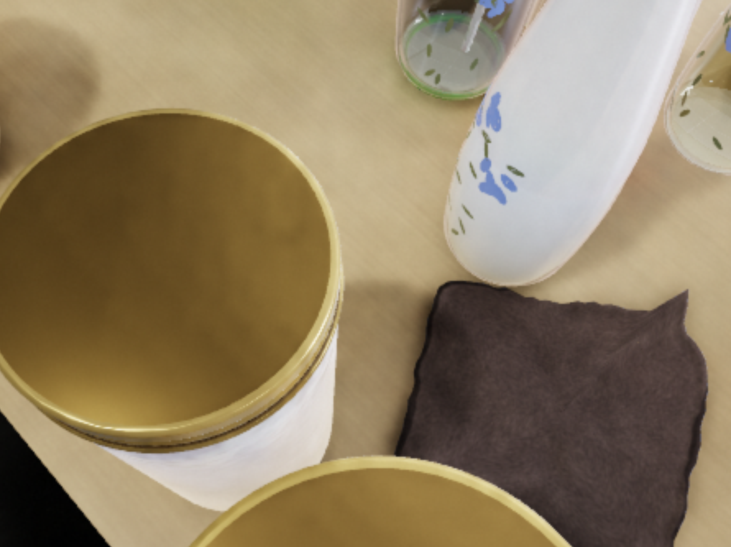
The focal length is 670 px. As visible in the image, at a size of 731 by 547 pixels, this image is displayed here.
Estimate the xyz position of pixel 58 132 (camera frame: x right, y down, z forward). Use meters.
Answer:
(-0.174, -0.079, 0.380)

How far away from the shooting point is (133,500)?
29.6 centimetres

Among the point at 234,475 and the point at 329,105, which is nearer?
the point at 234,475

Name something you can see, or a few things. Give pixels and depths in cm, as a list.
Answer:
- white pump bottle [542,101]: 24.2 cm

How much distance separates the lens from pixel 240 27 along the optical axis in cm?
42.0

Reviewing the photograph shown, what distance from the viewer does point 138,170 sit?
170mm

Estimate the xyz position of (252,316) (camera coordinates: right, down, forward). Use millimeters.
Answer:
(-27, 10, 155)

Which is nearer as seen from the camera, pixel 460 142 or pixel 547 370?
pixel 547 370

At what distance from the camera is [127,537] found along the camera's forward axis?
28.9 cm

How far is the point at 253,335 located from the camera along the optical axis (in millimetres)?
153

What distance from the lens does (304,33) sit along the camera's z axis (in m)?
0.420

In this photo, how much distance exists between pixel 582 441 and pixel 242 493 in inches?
6.52

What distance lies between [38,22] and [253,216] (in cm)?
32.9

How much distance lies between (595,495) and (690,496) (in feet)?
0.151

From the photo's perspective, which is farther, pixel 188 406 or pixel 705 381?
pixel 705 381

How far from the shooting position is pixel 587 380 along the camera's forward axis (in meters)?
0.331

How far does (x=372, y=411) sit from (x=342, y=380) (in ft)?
0.070

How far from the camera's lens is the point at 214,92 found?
0.398m
